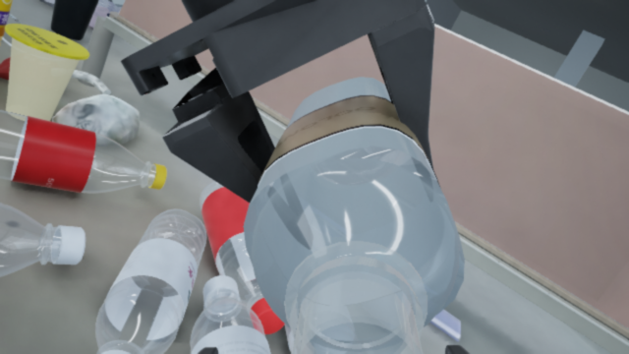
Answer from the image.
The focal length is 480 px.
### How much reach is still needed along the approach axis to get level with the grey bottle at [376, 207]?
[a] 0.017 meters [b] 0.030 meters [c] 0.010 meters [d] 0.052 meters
b

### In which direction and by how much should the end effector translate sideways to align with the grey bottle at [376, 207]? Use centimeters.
1.2 centimeters right

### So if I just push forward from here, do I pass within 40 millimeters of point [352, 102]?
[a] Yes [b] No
a

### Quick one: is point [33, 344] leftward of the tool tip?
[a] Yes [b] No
a

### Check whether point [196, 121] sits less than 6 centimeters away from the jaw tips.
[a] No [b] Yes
a

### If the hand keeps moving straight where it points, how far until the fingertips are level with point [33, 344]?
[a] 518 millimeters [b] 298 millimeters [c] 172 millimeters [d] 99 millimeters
c

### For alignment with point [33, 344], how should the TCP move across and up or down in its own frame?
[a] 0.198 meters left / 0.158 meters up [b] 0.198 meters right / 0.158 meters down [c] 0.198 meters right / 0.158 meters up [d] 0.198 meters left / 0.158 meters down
d

